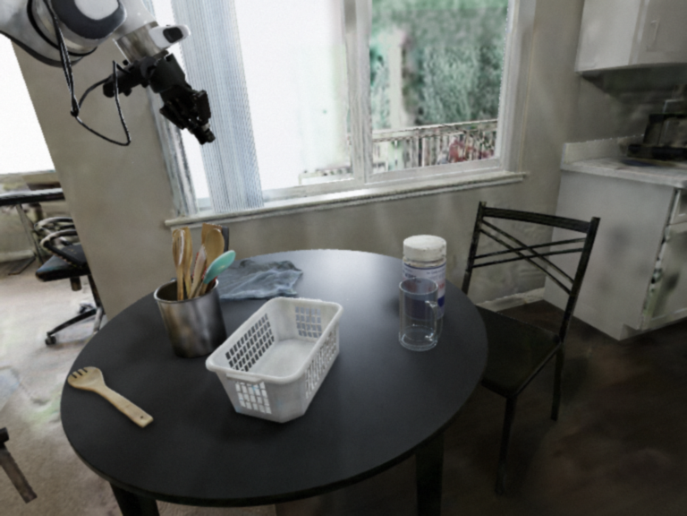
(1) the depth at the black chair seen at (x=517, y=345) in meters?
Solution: About 1.35 m.
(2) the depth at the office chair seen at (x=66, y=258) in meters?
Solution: About 2.09 m.
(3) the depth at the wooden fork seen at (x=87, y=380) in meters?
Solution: About 0.84 m.
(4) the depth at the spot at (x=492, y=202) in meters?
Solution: About 2.15 m.
